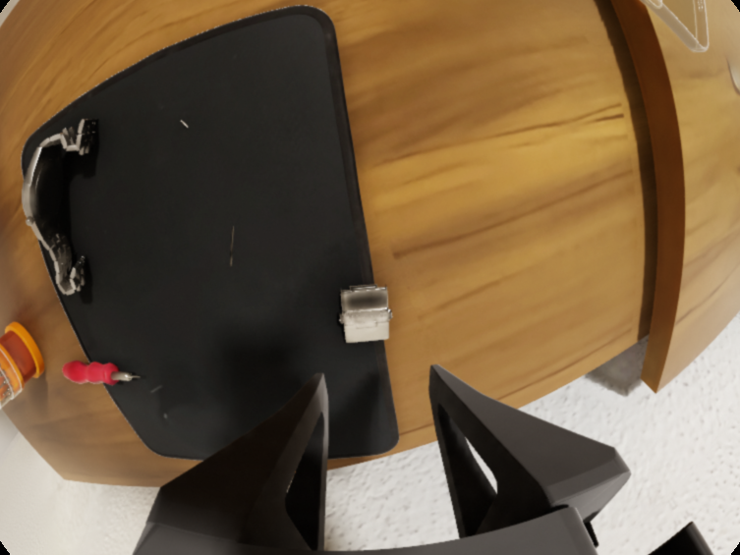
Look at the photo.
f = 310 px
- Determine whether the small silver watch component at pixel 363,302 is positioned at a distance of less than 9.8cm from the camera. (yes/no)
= No.
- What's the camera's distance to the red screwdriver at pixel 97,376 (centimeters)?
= 14.9
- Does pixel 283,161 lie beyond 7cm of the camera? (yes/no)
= Yes.
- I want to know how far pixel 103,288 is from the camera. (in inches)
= 5.5
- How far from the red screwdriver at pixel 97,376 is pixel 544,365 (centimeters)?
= 30.5
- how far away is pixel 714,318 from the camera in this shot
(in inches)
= 6.1
